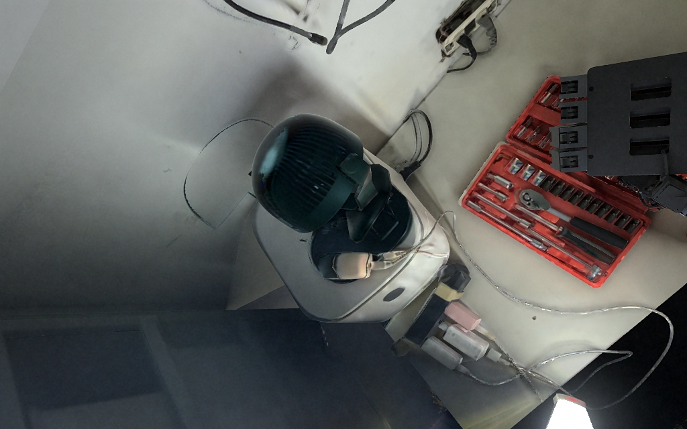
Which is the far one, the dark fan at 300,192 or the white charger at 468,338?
the white charger
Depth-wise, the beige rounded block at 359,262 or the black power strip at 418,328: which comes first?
the beige rounded block
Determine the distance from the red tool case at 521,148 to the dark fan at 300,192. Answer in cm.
41.8 cm
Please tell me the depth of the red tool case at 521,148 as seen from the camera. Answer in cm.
67.6 cm
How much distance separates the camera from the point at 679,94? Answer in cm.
42.7 cm
